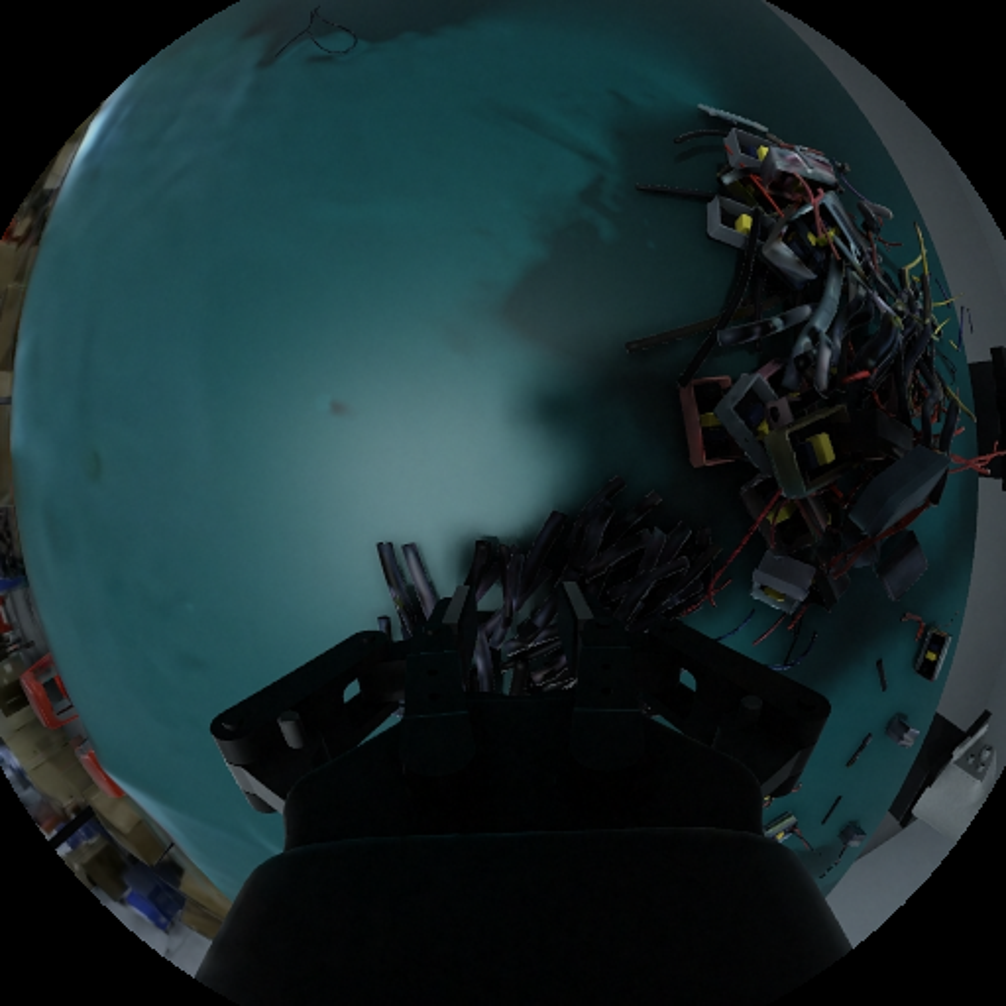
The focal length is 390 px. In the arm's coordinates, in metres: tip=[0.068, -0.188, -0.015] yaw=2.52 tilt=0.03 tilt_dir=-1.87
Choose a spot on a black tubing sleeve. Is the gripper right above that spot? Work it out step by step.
Black tubing sleeve: at (588, 549)
Spot straight below the gripper: (516, 577)
Error right in the image ≈ 0.036 m
Error up in the image ≈ 0.013 m
Image right, in the arm's axes = (cos(yaw), sin(yaw)) = (cos(2.52), sin(2.52)) = (-0.813, 0.582)
Image up, in the arm's axes = (-sin(yaw), cos(yaw)) = (-0.582, -0.813)
Move = error right × image right + error up × image up = 0.036 × (-0.813, 0.582) + 0.013 × (-0.582, -0.813) = (-0.037, 0.010) m
New position = tip + move = (0.068, -0.188) + (-0.037, 0.010) = (0.031, -0.178) m
Distance to move = √((-0.037)² + 0.010²) = 0.038 m
Lined up (within 0.02 m)? 0.038 ≥ 0.02, so no
